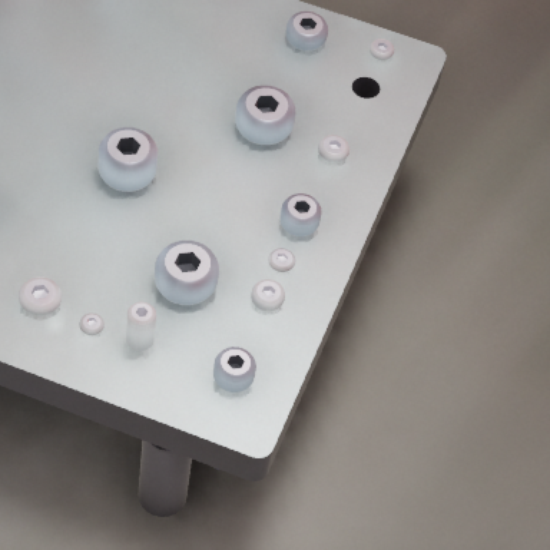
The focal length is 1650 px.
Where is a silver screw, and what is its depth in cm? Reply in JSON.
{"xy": [121, 146], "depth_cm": 33.6}
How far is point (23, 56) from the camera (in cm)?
35.6
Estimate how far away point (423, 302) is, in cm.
37.3
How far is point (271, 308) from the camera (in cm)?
32.0
